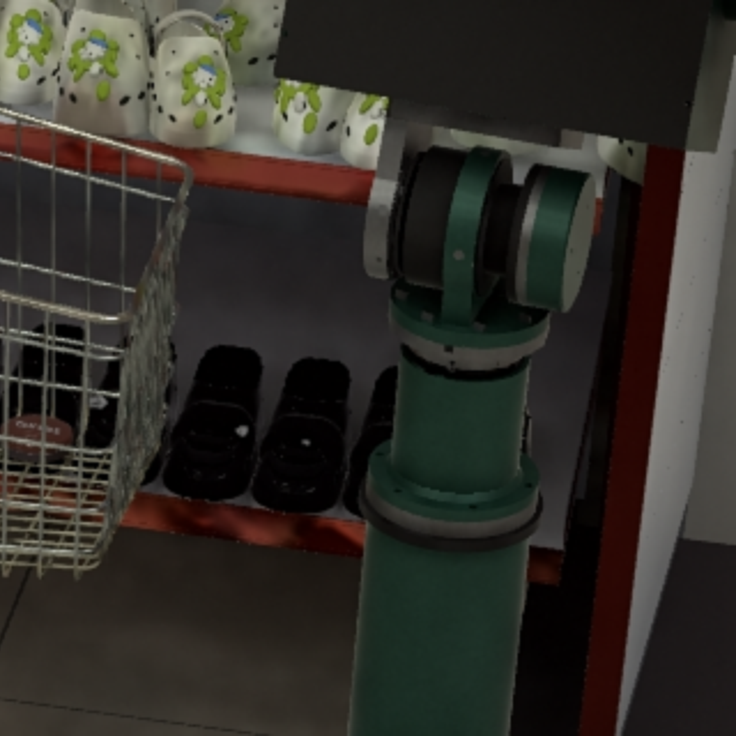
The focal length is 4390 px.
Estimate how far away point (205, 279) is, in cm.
450.6
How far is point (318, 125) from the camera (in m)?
3.927
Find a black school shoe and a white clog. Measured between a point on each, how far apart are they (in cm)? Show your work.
Black school shoe: pixel (288, 447), depth ≈ 409.6 cm
White clog: pixel (205, 93), depth ≈ 392.3 cm
Gap across the image ≈ 32.9 cm
Depth gap = 409.6 - 392.3 = 17.3 cm
Straight-line distance = sqrt(gap across the image^2 + depth gap^2) = sqrt(32.9^2 + 17.3^2) = 37.2 cm
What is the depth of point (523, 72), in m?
3.255
